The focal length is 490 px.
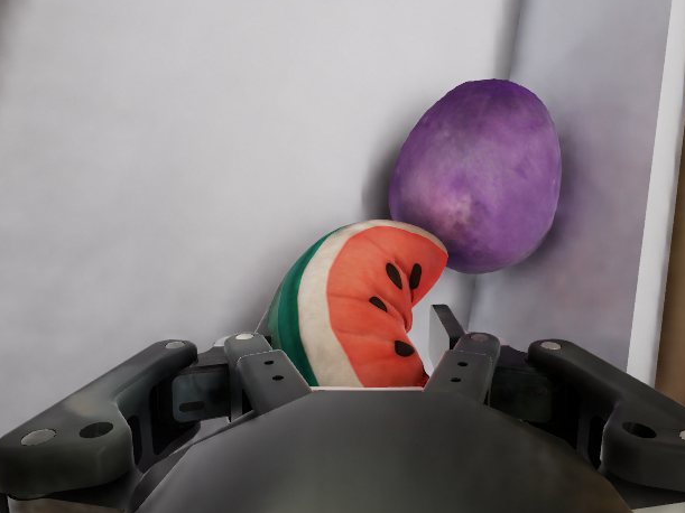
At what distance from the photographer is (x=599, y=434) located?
11.7 centimetres

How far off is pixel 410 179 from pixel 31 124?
0.483 ft

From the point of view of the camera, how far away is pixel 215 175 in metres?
0.211

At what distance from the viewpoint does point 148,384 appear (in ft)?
0.397

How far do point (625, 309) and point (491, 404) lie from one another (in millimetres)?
63

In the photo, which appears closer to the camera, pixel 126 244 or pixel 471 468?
pixel 471 468

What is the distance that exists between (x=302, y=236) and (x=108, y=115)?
0.092m

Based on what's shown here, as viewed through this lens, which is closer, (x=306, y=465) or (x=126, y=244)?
(x=306, y=465)

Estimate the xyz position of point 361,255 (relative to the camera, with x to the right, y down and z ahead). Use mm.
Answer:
(7, 0, 172)

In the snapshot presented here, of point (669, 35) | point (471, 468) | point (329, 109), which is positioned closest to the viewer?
point (471, 468)

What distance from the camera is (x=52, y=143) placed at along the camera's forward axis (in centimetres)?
19.2

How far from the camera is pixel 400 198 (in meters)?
0.203

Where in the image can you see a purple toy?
[457, 167]

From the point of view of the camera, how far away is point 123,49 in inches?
7.97

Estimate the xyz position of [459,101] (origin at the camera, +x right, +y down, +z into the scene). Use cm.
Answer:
(4.7, -6.2, 19.7)

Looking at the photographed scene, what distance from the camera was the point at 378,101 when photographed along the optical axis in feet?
0.783

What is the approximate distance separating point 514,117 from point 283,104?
100mm

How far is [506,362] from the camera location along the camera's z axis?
13.9 centimetres
